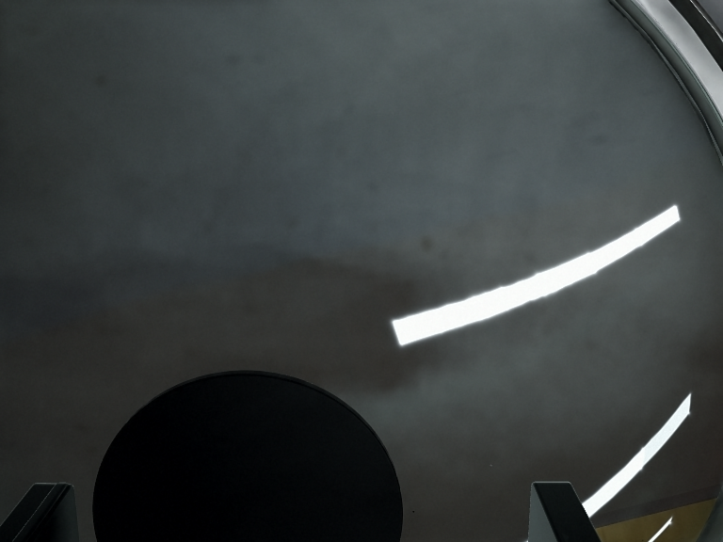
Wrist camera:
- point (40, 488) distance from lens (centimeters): 14.4
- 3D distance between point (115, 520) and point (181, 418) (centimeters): 2.4
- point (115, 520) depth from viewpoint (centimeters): 14.7
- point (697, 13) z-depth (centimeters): 17.8
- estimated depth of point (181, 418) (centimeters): 14.2
